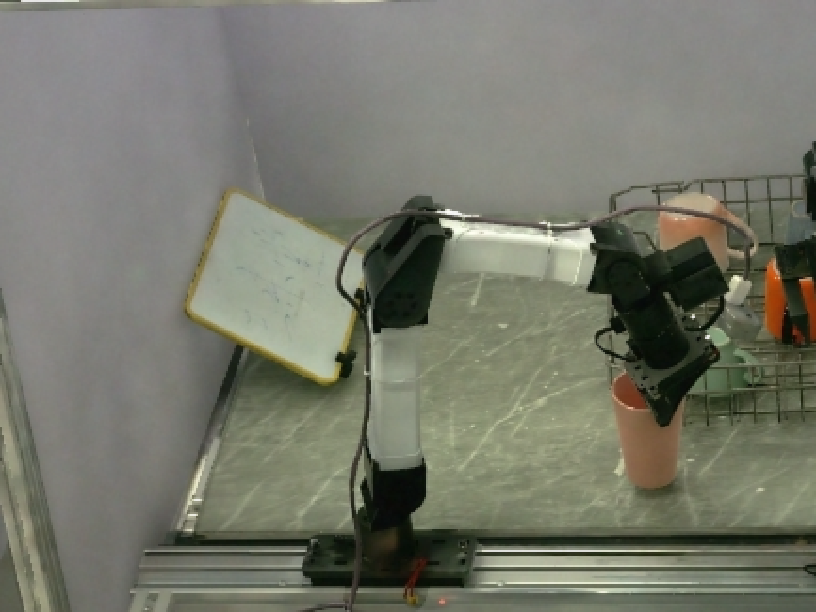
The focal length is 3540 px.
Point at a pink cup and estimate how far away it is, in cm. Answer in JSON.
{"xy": [641, 462], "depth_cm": 419.6}
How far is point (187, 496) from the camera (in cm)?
440.8
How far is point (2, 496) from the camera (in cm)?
374.4
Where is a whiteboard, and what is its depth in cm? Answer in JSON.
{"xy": [257, 298], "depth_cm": 449.8}
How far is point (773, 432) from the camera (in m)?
4.324
